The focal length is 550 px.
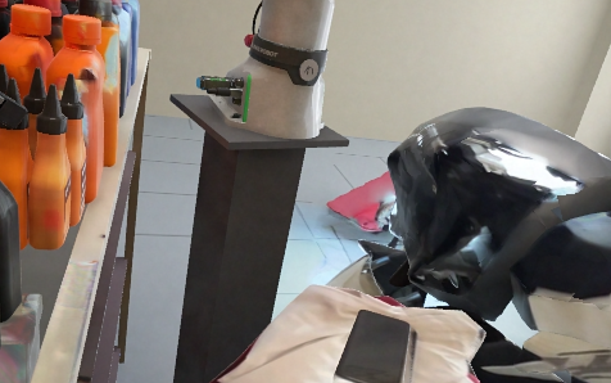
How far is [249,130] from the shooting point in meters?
0.876

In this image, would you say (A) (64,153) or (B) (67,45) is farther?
(B) (67,45)

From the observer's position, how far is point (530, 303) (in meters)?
1.378

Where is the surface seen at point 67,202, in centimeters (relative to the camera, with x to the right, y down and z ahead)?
(-23.4, 1.1, 55.7)

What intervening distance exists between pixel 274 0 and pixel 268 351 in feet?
1.633

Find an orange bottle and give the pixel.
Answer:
(45, 216)

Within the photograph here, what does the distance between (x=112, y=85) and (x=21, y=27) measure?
12.1 cm

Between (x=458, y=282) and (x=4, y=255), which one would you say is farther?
(x=458, y=282)

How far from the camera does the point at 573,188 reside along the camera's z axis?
128.9cm

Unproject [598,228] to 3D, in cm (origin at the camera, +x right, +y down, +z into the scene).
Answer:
(74.9, 9.4, 135.6)

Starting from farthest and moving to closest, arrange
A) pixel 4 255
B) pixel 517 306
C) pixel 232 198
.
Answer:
pixel 517 306 > pixel 232 198 > pixel 4 255

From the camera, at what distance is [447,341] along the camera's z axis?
0.755 metres

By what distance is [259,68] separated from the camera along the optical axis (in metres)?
0.854

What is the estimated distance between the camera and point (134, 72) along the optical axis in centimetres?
112.4

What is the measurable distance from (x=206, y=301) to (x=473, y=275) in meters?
0.681

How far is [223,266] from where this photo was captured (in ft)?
3.192

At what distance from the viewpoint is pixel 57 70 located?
59.5cm

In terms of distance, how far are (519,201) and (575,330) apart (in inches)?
16.57

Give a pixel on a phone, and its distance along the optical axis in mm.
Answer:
(362, 352), 674 mm
